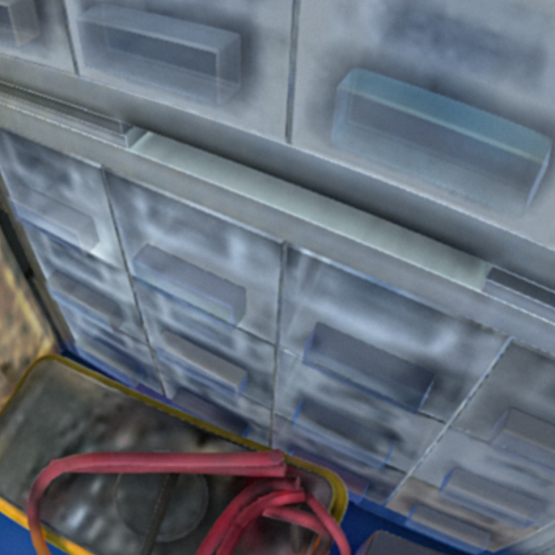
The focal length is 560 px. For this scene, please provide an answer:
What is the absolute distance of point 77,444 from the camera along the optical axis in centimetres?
24.3

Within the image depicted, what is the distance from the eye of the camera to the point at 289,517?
0.694 ft

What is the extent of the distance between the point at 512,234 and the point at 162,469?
17.4 centimetres

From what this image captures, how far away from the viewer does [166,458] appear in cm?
21.7

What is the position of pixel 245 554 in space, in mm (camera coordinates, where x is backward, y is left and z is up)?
(-214, 13, -116)

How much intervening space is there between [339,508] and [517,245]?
0.166 metres

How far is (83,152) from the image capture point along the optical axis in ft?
0.528

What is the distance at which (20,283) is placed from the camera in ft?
0.791

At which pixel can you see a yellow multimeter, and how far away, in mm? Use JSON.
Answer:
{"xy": [49, 470], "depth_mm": 223}

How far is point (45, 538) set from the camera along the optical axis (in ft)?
0.728

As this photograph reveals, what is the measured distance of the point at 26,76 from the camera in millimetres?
146

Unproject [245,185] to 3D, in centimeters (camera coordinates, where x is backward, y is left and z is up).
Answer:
(-14.1, 0.8, 2.4)

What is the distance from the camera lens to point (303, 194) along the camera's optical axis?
140 millimetres

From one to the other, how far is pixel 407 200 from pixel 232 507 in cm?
15.5
